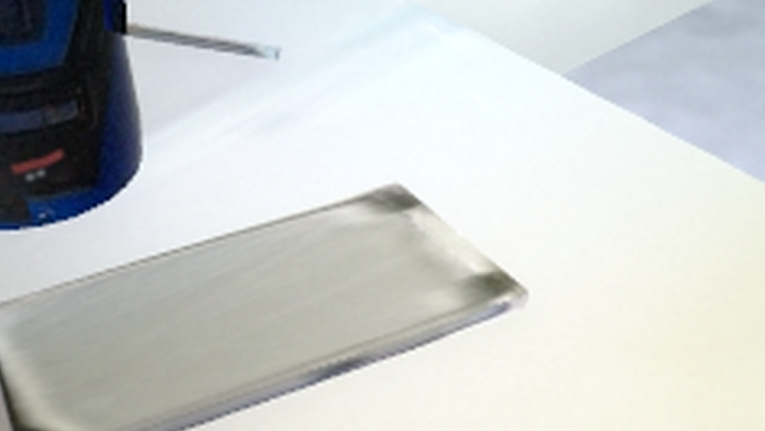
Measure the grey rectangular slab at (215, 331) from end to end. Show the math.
Actual span ≈ 16.8 cm
Edges: (0, 398), (478, 250)
Span in pixels = √((478 - 0)² + (398 - 250)²) = 500 px
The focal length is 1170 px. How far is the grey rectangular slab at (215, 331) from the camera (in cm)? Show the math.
Distance from the camera = focal length × actual span / span in pixels = 1170 × 16.8 / 500 = 39.3 cm
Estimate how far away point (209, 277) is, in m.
0.397
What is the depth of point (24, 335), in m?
0.367
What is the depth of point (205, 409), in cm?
35.3
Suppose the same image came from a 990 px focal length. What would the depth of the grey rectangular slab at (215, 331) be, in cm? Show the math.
Distance from the camera = focal length × actual span / span in pixels = 990 × 16.8 / 500 = 33.3 cm
